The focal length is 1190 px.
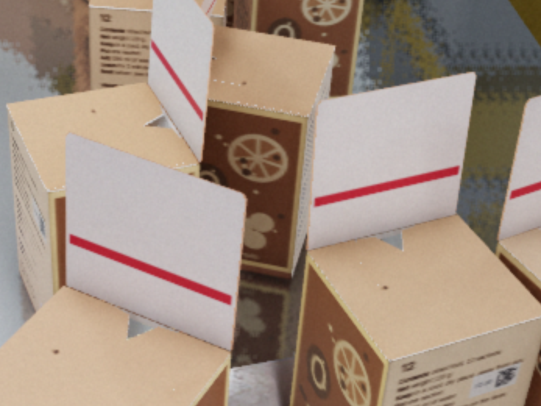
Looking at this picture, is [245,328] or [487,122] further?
[487,122]

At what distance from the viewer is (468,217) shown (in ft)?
2.270

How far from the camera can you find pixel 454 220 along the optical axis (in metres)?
0.513

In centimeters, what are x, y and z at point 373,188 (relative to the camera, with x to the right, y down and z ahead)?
(4.2, -0.6, 48.9)

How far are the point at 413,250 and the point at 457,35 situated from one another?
0.410m

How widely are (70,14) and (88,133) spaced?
1.080ft

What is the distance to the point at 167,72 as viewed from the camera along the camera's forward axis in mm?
558

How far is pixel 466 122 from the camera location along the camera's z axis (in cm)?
49.3

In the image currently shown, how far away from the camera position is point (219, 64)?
60.5 centimetres

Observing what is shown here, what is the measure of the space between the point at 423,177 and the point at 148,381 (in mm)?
150

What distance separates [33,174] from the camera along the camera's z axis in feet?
1.751

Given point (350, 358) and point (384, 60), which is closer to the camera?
point (350, 358)

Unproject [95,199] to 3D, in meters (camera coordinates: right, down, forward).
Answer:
(-0.063, -0.001, 0.434)

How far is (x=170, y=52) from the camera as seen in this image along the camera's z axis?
550 millimetres

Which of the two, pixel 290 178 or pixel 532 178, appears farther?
pixel 290 178

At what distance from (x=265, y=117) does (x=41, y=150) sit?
0.363ft

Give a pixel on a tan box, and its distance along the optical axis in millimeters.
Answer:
(424, 352), 448 millimeters

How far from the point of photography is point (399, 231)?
1.667 ft
